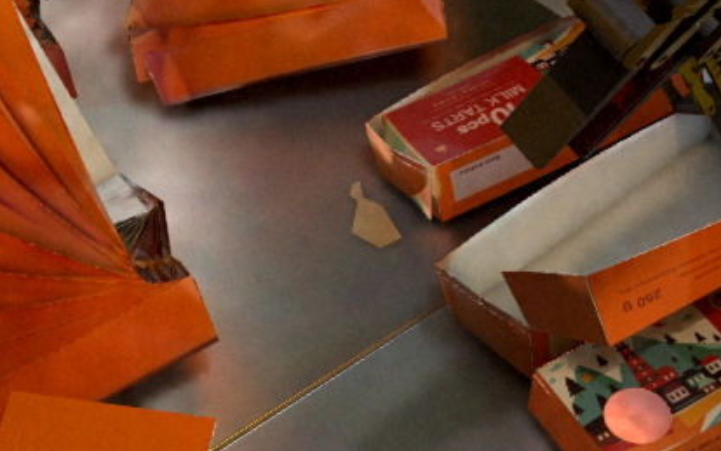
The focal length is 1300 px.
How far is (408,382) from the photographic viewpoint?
0.901 m

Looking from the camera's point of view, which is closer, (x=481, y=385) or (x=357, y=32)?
(x=481, y=385)

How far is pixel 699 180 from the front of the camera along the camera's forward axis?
0.976 m

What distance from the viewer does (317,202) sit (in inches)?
40.36

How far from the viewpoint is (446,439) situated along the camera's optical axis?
86.7 centimetres

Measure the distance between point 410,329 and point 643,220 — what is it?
19.0 cm

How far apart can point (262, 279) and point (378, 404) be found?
14.7 centimetres

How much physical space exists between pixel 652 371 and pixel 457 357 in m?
0.146

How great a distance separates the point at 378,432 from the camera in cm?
87.6

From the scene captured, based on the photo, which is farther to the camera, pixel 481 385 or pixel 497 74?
pixel 497 74

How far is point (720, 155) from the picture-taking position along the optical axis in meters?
0.987

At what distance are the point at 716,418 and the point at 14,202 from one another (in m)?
0.444

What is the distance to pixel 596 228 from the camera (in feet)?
3.151

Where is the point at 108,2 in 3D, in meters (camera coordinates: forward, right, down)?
(1.236, -0.243, -0.215)

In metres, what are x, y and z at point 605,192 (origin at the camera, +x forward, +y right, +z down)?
(0.961, 0.178, -0.024)

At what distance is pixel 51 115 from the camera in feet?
2.620
